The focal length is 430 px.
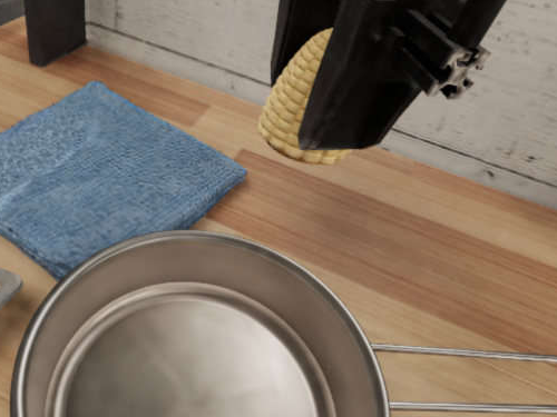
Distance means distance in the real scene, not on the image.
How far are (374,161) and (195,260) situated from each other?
5.71 inches

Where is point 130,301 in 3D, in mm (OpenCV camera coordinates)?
(-54, 34, 146)

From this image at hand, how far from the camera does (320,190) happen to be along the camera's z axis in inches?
9.01

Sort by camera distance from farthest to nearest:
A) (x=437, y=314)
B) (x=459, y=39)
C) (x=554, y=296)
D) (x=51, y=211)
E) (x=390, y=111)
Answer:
1. (x=554, y=296)
2. (x=437, y=314)
3. (x=51, y=211)
4. (x=390, y=111)
5. (x=459, y=39)

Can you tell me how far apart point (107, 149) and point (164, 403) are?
123 mm

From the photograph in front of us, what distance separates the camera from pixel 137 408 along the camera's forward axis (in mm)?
122

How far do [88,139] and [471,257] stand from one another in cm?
18.9

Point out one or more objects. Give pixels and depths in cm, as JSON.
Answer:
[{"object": "blue folded cloth", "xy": [75, 196], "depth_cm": 16.9}]

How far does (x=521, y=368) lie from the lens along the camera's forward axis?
0.18 meters

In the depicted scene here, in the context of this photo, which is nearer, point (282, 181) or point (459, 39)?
point (459, 39)

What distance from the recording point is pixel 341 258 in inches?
7.76

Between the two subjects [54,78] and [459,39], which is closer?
[459,39]

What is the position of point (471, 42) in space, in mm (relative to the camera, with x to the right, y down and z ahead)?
(36, -33, 97)

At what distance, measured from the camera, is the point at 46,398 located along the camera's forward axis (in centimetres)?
11.1

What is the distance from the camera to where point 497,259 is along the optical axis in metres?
0.23

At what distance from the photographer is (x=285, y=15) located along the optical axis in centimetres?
15.1

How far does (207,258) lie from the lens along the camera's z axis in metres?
0.15

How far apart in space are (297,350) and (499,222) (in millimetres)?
145
